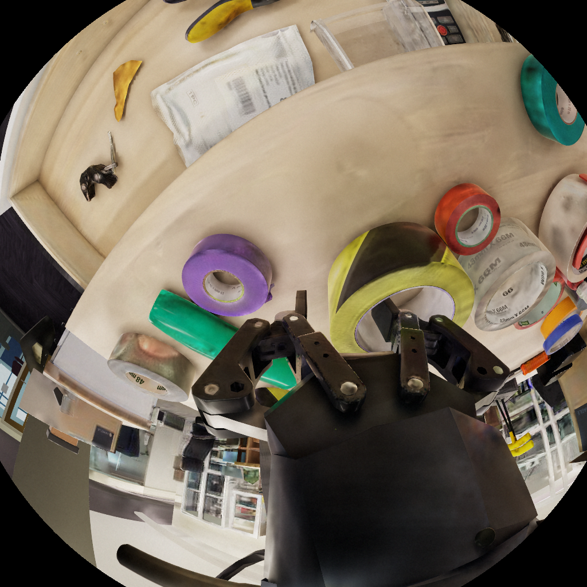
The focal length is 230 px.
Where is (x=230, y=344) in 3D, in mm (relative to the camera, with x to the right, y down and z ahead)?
(-29, 23, 101)

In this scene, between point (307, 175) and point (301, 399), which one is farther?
point (307, 175)

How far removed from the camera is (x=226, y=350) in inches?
3.81

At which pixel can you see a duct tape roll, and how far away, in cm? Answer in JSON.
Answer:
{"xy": [160, 381], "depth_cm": 27.0}

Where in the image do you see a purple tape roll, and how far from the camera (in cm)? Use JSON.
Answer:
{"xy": [248, 262], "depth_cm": 15.8}

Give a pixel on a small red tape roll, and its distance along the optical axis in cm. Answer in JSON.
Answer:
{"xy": [478, 240], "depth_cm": 13.4}

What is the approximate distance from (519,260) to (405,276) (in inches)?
3.82

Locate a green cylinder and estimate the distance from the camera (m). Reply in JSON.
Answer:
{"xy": [195, 322], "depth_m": 0.208}

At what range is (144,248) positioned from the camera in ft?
0.573

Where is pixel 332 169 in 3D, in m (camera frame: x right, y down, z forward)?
(0.024, -0.077, 0.129)

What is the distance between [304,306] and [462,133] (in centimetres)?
15.7

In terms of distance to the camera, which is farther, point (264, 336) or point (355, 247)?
point (355, 247)

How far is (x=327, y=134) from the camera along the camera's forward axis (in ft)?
0.372

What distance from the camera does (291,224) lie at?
0.520ft

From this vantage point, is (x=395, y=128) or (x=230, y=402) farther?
(x=395, y=128)

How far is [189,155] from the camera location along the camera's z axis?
23.7 centimetres

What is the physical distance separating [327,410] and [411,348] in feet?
0.149

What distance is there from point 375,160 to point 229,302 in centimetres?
15.2

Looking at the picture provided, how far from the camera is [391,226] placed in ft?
0.485

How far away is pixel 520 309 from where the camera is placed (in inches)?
5.89

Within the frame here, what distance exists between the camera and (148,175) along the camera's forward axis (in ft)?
0.857
